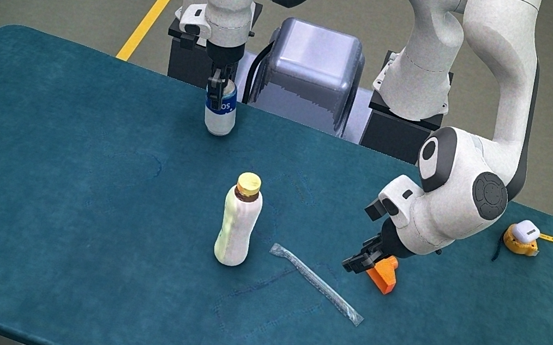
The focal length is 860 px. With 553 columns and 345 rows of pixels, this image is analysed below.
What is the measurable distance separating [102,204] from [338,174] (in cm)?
50.4

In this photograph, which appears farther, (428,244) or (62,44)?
(62,44)

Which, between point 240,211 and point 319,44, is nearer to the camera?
point 240,211

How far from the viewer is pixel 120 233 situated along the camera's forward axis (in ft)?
5.315

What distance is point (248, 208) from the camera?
148.6 centimetres

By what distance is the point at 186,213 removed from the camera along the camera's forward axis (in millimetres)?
1683

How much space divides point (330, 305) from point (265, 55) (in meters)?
0.724

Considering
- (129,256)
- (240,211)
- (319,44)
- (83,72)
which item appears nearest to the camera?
(240,211)

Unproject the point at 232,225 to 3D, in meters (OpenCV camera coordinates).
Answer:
(-0.078, 0.093, 1.522)

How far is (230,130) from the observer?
181.4 centimetres

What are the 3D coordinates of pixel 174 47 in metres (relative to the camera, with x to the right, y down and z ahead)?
(-0.242, -0.296, 2.027)

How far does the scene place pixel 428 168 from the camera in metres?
1.325

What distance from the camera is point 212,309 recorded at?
1.552m

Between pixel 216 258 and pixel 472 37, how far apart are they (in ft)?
2.066

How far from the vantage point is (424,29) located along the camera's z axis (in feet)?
5.943

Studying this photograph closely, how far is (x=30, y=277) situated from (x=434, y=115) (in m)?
0.981

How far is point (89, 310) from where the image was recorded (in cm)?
150.1
